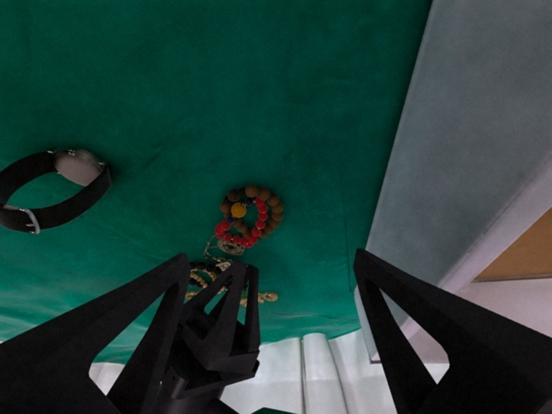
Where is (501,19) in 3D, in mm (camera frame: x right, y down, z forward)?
(81, -67, 78)

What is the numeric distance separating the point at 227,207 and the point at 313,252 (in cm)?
13.8

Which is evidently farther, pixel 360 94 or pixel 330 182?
pixel 330 182

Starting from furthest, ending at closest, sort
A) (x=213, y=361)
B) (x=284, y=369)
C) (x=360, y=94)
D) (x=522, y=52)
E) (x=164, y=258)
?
(x=284, y=369) → (x=164, y=258) → (x=213, y=361) → (x=360, y=94) → (x=522, y=52)

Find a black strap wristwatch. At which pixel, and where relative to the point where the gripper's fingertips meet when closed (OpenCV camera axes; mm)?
(81, 163), offset (-156, -64, 60)

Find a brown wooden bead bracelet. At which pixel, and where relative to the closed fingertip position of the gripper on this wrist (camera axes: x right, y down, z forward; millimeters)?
(264,232), offset (-10, 1, 128)

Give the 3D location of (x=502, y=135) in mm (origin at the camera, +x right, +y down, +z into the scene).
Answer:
(85, -27, 81)

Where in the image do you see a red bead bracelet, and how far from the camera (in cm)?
(238,208), 20.7 cm

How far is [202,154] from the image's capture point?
7.11 inches

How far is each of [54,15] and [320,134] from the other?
0.551 feet

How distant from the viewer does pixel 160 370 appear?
89mm

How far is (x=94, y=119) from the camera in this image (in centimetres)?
15.8

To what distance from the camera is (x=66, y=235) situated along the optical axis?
254 mm

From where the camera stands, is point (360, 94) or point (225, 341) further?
point (225, 341)

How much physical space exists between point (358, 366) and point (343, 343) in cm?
5.7

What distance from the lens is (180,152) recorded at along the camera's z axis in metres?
0.18

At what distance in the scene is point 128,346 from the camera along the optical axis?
626 mm

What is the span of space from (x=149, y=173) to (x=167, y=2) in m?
0.13

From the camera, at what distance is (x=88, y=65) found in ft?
0.44

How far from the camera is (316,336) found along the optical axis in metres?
0.54
